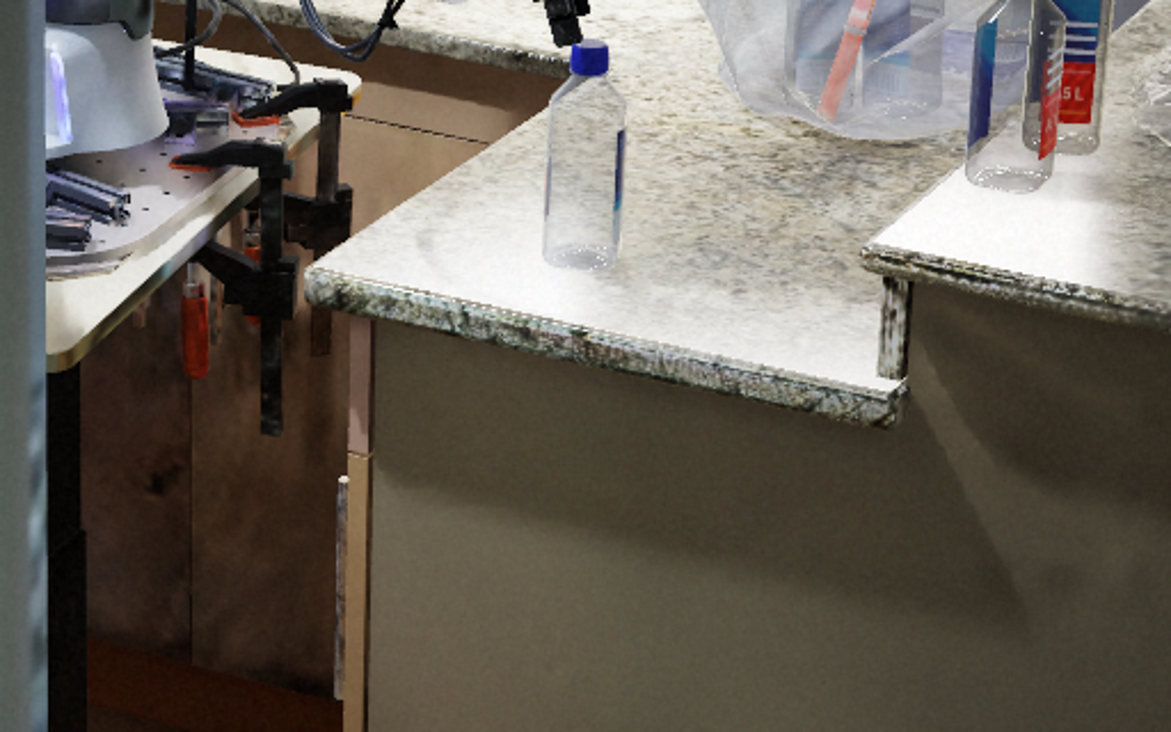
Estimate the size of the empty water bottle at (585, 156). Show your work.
Physical size: about 15.7 cm
Opposite edges: (580, 269), (589, 75)
Apparent size = sqrt((589 - 580)^2 + (269 - 75)^2) = 194 px
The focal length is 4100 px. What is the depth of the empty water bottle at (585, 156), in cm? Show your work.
Depth = focal length * physical size / apparent size = 4100 * 15.7 / 194 = 331.8 cm
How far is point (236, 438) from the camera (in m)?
4.067
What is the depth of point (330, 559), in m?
4.068
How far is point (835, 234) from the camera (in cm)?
335.1
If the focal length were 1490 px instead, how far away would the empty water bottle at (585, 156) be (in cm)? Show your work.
Depth = focal length * physical size / apparent size = 1490 * 15.7 / 194 = 120.6 cm
